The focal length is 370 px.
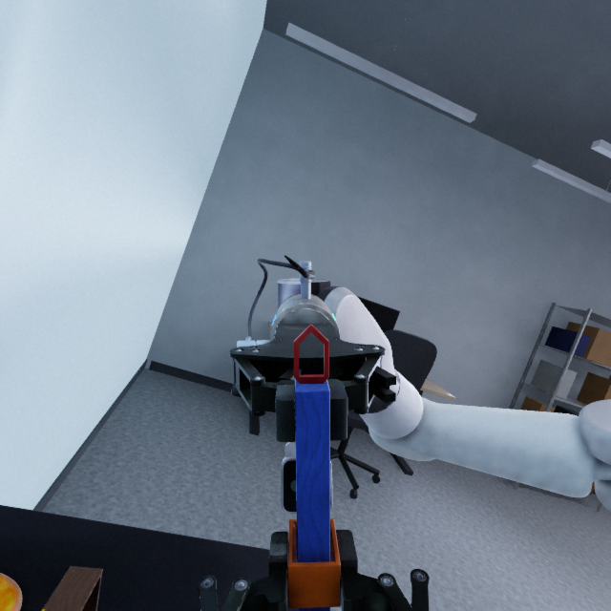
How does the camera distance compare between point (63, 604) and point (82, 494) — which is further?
point (82, 494)

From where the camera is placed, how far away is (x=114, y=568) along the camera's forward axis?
1.857ft

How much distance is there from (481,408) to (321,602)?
0.469m

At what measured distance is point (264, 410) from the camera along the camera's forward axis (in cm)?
17.6

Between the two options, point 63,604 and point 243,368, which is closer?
point 243,368

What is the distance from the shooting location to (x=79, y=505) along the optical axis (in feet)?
5.225

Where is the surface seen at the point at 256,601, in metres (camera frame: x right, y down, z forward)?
(-0.019, 0.116, 0.146)

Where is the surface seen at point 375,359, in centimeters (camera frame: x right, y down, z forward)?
(3.9, 3.0, 20.7)

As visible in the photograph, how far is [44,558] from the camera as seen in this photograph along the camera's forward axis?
0.545m

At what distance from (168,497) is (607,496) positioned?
6.096 ft

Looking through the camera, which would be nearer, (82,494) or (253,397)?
(253,397)

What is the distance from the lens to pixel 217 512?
184.0cm

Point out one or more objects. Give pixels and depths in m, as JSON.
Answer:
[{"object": "blue brush", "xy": [312, 532], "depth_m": 0.156}]

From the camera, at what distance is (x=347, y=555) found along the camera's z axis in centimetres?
16.1

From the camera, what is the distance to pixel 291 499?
30.1 cm

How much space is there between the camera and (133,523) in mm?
1597

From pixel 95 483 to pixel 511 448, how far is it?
6.198 feet

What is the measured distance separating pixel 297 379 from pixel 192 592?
1.997ft
